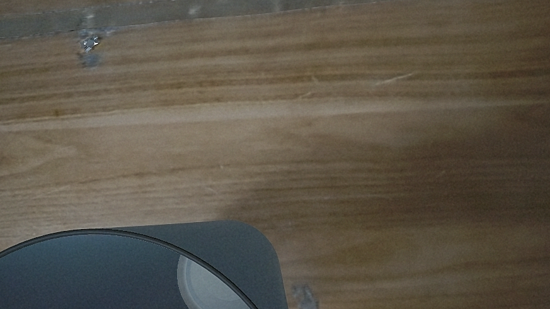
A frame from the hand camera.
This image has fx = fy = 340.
What's the length of the vector from pixel (271, 124) to pixel (13, 176), in inches?
Answer: 7.6 inches
How far off is pixel (481, 138) from pixel (331, 301), in inches?
Answer: 5.9 inches
At what distance from the camera does pixel (136, 132) appear, in inches?
Answer: 9.7 inches
